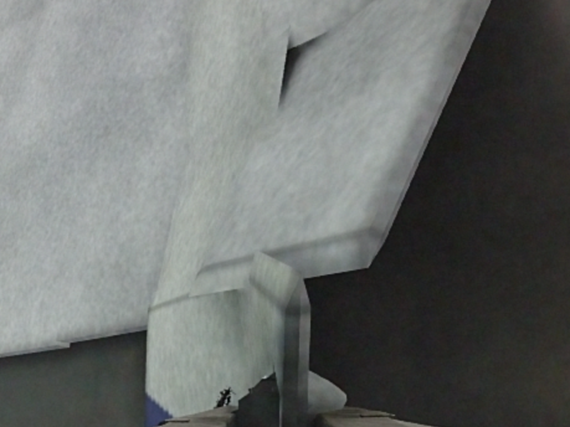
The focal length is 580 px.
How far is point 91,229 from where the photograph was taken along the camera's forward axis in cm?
24.7

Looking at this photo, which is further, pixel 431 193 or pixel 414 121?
pixel 431 193

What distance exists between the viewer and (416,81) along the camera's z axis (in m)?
0.113

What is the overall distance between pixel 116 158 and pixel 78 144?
32 millimetres

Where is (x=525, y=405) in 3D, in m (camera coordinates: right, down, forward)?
(0.056, 0.045, 0.140)

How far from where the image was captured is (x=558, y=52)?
0.157 meters

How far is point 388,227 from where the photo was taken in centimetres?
10.1

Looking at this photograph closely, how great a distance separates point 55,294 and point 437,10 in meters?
0.199

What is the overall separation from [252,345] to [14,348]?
0.582ft

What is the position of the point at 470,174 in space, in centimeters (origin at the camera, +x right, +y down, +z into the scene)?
(5.0, -1.1, 16.2)

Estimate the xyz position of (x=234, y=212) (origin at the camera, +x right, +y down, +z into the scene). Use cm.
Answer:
(-1.3, 0.0, 14.2)

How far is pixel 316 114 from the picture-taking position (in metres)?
0.137

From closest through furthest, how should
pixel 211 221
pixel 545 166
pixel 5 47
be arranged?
pixel 545 166, pixel 211 221, pixel 5 47

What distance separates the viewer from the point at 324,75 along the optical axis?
0.477 feet

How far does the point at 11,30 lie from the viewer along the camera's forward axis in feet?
1.138

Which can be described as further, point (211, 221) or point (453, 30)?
point (211, 221)

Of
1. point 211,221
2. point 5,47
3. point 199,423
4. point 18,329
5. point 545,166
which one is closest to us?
point 199,423

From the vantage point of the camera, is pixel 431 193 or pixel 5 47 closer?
pixel 431 193

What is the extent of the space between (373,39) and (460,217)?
55 millimetres

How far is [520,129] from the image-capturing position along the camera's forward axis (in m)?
0.157

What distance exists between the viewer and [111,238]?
23.7 cm

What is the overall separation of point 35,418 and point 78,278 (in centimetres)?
6.2

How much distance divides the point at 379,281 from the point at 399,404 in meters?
0.033
